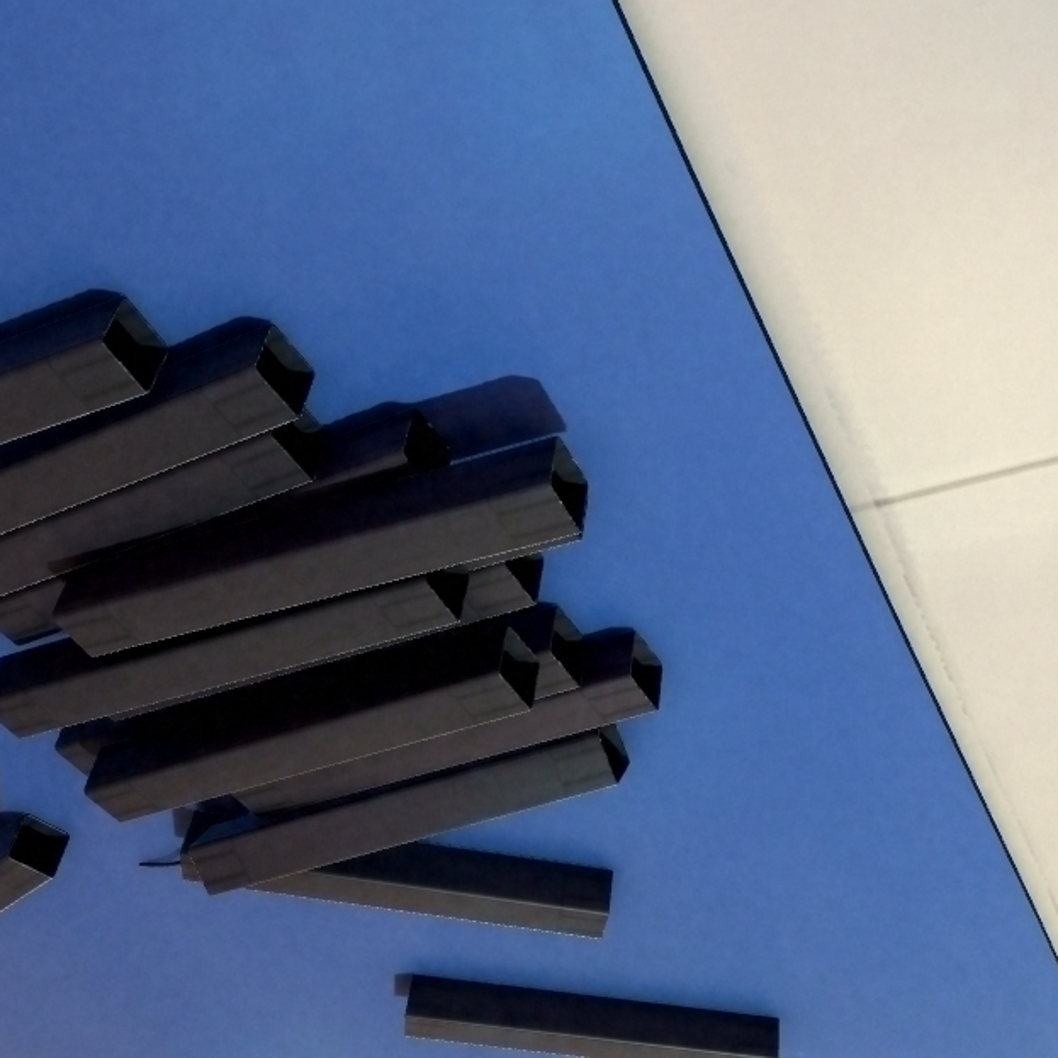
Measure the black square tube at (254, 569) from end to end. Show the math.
Actual span ~ 16.8 cm
Edge pixels: (57, 623), (585, 479)
Apparent span = sqrt((585 - 57)**2 + (623 - 479)**2) = 547 px
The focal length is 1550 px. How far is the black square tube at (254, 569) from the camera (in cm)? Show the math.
Distance from the camera = focal length * actual span / apparent span = 1550 * 16.8 / 547 = 47.6 cm
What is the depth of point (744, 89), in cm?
38.6
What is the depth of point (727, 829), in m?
0.61
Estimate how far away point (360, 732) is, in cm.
50.2
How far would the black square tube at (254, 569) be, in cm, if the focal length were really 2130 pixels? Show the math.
Distance from the camera = focal length * actual span / apparent span = 2130 * 16.8 / 547 = 65.4 cm
